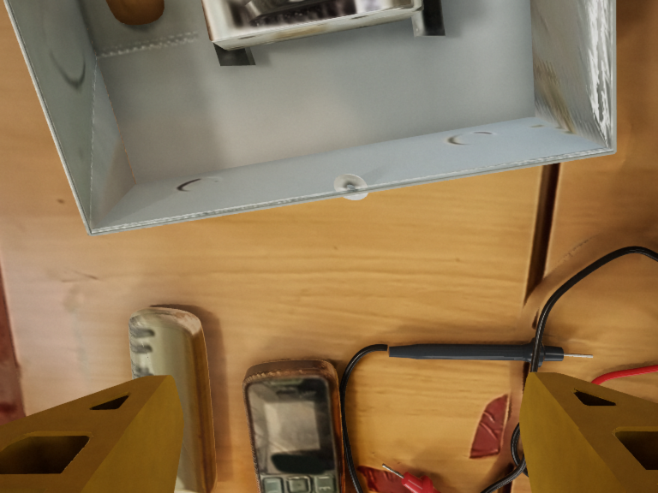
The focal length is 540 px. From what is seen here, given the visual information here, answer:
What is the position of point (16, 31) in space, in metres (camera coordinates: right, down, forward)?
(-0.111, -0.077, 0.191)

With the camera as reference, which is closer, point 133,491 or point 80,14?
point 133,491

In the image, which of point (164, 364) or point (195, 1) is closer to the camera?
point (195, 1)

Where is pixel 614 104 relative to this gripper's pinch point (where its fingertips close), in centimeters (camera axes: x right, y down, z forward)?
(10.0, -7.8, 9.8)

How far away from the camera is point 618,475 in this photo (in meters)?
0.06

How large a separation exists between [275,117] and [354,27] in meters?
0.06

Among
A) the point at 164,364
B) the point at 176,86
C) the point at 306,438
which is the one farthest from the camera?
the point at 306,438

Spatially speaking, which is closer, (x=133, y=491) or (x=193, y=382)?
(x=133, y=491)

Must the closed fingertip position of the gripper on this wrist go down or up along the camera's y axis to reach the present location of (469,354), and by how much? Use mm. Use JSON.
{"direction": "down", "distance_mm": 37}

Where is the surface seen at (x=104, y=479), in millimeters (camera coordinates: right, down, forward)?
(-28, 29, 67)

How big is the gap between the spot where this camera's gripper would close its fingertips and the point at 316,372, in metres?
0.21

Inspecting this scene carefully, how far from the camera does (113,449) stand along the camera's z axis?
0.231 ft

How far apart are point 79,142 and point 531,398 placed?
0.20 meters

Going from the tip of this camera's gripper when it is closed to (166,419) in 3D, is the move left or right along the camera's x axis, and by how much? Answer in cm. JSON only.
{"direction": "left", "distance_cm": 3.2}

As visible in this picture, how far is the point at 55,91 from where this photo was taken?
0.21 meters

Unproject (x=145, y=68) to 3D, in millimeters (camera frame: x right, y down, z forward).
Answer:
(-91, -88, 265)

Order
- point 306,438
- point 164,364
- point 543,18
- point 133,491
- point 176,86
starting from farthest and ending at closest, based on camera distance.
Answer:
point 306,438 > point 164,364 > point 176,86 > point 543,18 > point 133,491

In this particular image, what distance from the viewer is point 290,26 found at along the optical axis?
0.639 feet

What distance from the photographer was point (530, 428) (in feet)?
0.30

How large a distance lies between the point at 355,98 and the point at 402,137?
1.21 inches

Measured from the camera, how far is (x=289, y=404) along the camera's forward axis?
312mm

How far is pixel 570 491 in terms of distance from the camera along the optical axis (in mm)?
75

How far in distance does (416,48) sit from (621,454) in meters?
0.23

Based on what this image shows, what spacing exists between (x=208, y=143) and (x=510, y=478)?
0.28 meters

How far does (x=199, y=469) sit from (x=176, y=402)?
10.08 inches

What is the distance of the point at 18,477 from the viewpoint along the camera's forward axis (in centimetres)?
6.4

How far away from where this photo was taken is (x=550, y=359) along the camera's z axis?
1.026ft
